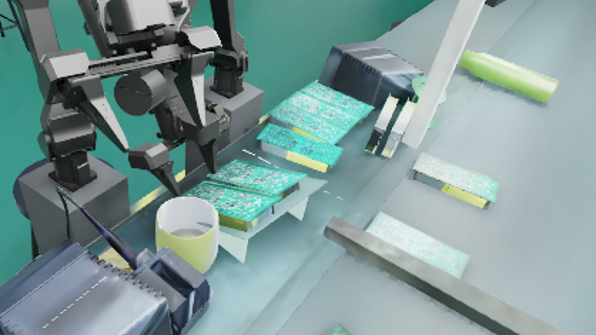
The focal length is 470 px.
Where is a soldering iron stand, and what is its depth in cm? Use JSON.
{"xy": [164, 270], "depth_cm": 67.2}
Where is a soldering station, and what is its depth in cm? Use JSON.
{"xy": [103, 310], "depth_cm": 57.7}
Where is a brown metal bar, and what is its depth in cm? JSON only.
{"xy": [456, 292], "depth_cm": 77.4}
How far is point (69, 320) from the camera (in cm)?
56.2
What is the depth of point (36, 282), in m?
0.59
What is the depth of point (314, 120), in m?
1.10
